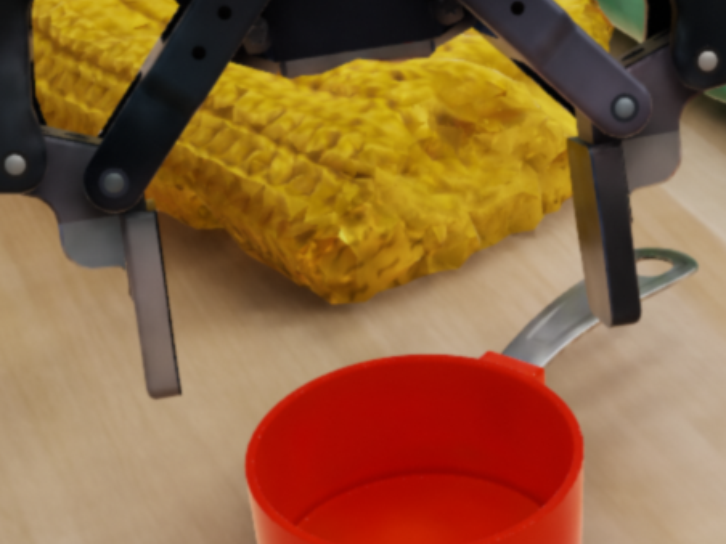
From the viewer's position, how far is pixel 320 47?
14.91 inches

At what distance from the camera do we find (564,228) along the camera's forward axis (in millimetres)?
566

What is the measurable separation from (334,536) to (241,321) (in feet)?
0.338

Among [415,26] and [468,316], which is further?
[468,316]

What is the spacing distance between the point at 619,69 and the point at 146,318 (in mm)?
104

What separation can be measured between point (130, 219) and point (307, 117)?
168 millimetres

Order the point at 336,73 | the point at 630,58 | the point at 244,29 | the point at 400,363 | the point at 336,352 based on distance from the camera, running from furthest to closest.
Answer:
the point at 336,73 > the point at 336,352 > the point at 400,363 > the point at 630,58 > the point at 244,29

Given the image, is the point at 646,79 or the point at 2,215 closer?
the point at 646,79

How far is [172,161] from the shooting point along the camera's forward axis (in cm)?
55.1

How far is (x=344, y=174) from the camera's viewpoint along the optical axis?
0.531 meters

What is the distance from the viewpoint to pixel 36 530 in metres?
0.465

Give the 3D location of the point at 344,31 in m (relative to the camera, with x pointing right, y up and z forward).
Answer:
(-0.004, 0.046, 0.378)

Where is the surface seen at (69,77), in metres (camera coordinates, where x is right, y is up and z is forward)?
(-0.087, 0.058, 0.585)

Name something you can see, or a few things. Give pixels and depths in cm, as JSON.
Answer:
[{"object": "red measuring cup", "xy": [440, 539], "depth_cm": 44.5}]

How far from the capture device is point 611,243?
39.3cm

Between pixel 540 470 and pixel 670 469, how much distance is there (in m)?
0.038

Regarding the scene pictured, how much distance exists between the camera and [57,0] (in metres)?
0.606

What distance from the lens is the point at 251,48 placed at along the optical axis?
0.378m
